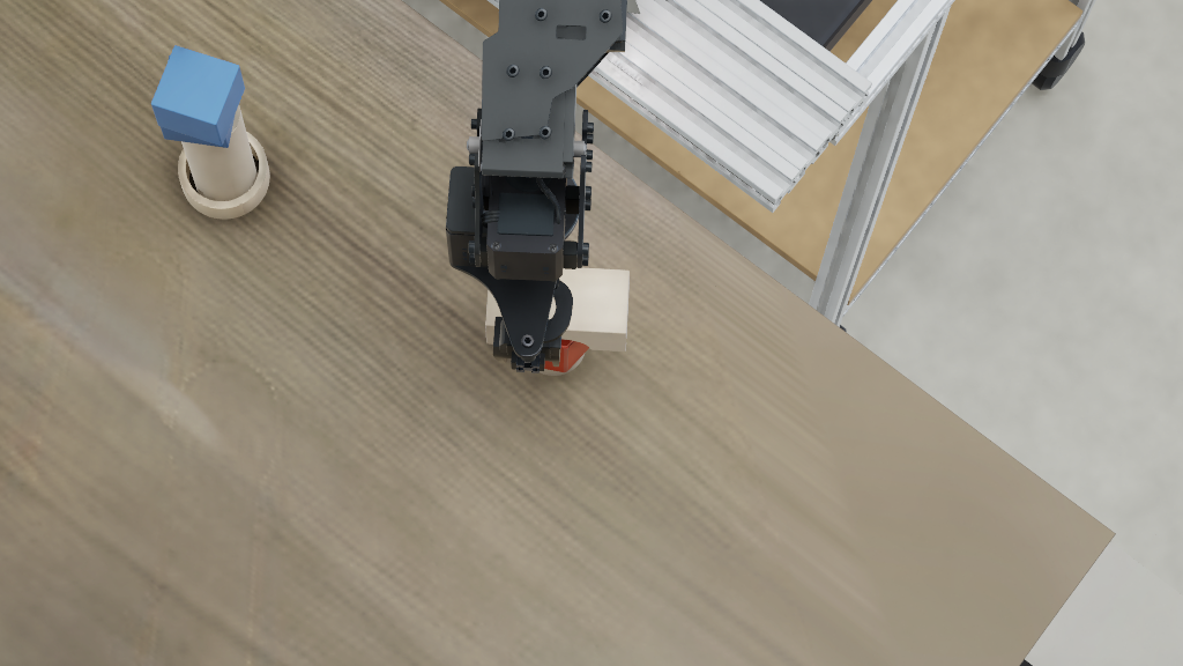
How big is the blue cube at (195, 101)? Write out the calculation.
Physical span ≈ 3.9 cm
Endpoints: (184, 135), (211, 56)
Apparent span = √((211 − 184)² + (135 − 56)²) = 83 px
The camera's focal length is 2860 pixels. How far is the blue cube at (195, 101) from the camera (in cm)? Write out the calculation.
Depth = focal length × physical span ÷ apparent span = 2860 × 3.9 ÷ 83 = 134.4 cm
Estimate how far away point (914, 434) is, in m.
1.358
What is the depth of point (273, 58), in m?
1.407
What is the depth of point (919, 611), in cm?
133.3
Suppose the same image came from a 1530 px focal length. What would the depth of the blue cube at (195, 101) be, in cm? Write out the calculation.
Depth = focal length × physical span ÷ apparent span = 1530 × 3.9 ÷ 83 = 71.9 cm
